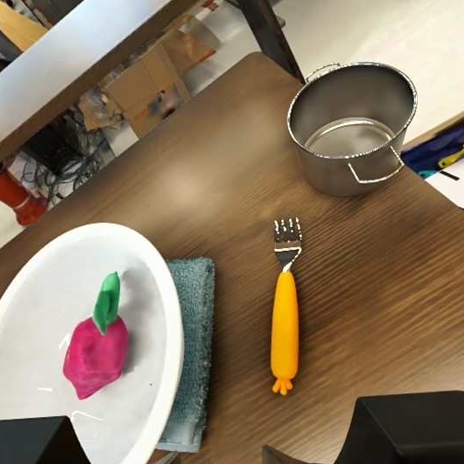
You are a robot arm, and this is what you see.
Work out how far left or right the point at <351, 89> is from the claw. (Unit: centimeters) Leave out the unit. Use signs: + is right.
13

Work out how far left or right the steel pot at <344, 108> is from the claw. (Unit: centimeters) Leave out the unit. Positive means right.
13

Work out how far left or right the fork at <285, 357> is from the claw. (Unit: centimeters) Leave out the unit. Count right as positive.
5

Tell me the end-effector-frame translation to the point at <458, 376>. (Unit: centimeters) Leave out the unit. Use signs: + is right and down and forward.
[17, 1, 6]

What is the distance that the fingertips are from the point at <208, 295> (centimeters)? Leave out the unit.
16

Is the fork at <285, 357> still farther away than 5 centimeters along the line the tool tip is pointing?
Yes.

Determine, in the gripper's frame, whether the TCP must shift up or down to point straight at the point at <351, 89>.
up

